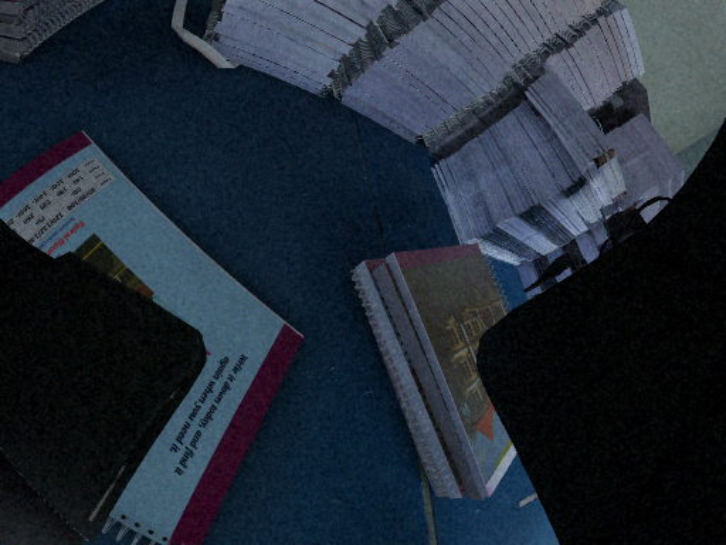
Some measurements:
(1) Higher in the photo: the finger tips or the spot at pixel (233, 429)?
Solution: The finger tips are higher in the photo.
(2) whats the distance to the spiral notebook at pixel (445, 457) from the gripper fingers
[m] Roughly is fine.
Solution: The fingertips are 0.30 m from the spiral notebook at pixel (445, 457).
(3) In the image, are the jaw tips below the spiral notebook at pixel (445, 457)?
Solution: No.
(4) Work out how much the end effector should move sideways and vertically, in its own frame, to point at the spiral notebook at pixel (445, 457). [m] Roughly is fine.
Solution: To line the gripper up with the spiral notebook at pixel (445, 457) in its own frame, it should move 0.10 m to the right and 0.25 m down.
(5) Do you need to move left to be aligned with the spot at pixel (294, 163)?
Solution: Yes.
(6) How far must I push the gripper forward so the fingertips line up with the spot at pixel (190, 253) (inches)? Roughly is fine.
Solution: 6 in along the approach axis.
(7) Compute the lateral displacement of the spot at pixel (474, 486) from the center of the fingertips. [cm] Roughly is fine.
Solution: 13 cm to the right to line up with the spot at pixel (474, 486).
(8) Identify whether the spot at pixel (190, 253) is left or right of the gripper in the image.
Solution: The answer is left.
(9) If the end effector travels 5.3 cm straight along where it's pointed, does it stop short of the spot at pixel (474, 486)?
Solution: Yes.
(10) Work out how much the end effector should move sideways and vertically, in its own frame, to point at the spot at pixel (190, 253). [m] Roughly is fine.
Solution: The in-plane displacement from the gripper axis to the spot at pixel (190, 253) amounts to 0.13 m to the left and 0.02 m down.
